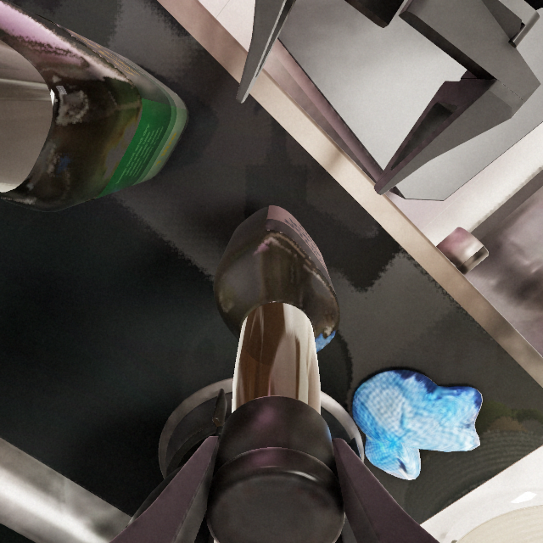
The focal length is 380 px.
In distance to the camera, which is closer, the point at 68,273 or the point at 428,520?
the point at 68,273

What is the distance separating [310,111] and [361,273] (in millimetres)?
806

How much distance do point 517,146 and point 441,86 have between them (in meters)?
1.015

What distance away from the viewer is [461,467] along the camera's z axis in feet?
1.337

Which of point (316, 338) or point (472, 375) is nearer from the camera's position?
point (316, 338)

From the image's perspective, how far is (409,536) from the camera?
0.061m

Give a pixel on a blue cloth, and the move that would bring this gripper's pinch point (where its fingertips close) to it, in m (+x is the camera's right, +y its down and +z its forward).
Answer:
(389,408), offset (0.114, 0.083, 0.262)

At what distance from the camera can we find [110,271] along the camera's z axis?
0.335 meters

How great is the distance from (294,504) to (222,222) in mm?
257

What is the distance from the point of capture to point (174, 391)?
0.379 metres

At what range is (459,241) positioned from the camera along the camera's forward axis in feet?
1.221

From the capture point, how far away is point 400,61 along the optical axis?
0.745 m

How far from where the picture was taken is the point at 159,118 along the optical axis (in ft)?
0.694

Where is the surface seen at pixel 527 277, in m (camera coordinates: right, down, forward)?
(0.549, 0.014, 0.807)

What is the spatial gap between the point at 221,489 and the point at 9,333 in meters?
0.366

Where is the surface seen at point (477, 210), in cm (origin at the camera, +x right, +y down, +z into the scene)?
(60.1, -17.7, 109.8)

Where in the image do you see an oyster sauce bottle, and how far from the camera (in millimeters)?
[287,296], 159 millimeters

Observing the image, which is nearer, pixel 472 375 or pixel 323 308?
pixel 323 308

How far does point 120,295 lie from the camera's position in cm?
34.3
